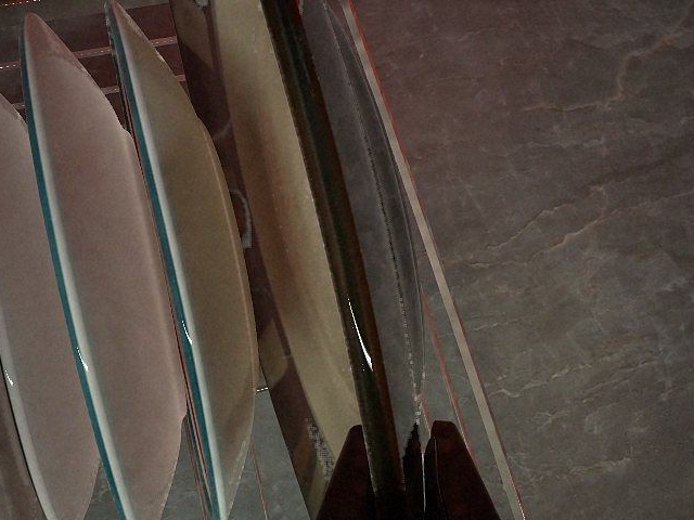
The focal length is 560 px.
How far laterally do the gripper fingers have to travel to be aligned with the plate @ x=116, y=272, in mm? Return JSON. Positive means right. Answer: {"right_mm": -74}
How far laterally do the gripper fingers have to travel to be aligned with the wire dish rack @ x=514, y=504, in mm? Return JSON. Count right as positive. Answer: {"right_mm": 53}
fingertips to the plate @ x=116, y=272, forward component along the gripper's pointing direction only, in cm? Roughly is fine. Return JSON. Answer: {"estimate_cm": 6}
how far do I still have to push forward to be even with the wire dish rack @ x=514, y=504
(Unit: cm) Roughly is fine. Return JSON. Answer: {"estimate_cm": 7}
